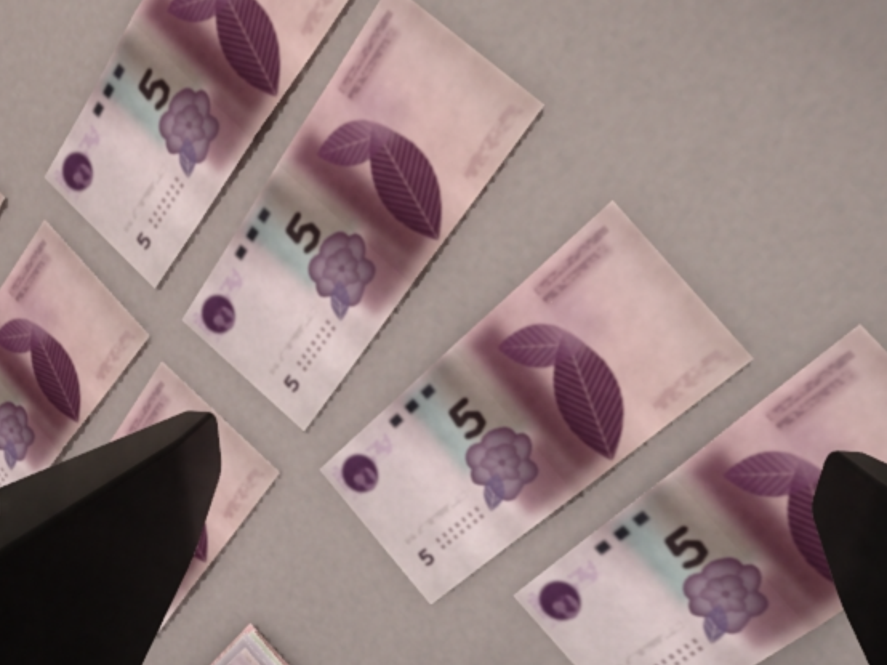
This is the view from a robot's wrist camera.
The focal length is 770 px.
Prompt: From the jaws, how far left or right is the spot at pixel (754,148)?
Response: 71 mm right

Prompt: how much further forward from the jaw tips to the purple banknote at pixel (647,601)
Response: 103 mm

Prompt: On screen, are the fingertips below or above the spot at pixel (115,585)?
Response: above

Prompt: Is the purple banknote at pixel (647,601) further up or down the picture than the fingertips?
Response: down

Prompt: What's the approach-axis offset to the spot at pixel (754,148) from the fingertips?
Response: 137 mm

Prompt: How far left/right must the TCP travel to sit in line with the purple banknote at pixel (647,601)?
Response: 53 mm right

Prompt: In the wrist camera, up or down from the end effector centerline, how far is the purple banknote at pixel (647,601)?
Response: 111 mm down

